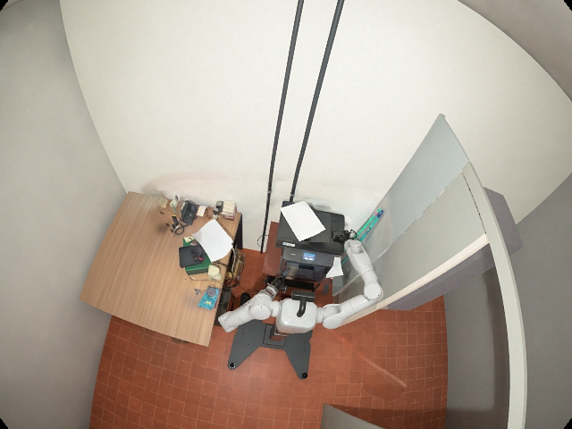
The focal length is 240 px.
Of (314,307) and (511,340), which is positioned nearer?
(511,340)

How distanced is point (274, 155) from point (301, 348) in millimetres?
1920

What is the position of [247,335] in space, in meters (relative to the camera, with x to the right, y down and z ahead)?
(-0.398, 1.240, 2.243)

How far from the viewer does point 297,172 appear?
167.5cm

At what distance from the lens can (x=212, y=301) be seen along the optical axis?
170.9 cm

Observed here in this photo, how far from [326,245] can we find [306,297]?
566 mm

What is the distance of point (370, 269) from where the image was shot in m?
1.320

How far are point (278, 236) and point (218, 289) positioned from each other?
66.1 centimetres

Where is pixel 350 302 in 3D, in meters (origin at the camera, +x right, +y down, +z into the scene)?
(0.364, 0.494, 1.264)

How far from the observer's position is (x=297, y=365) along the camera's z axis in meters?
2.137

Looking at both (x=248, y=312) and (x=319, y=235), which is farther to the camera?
(x=319, y=235)

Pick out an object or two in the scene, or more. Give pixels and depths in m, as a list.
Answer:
- black tray [191,257]: 1.787 m
- dark grey pole [332,30]: 0.870 m
- black multifunction printer [311,266]: 1.733 m
- white paper sheet [303,215]: 1.745 m

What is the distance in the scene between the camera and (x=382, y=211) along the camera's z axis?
173.6cm

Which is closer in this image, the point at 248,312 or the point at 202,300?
the point at 248,312

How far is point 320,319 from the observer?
1.269 meters

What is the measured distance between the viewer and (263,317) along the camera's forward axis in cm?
125.2

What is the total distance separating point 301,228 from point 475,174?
45.33 inches

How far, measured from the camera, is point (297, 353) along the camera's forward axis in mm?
2209
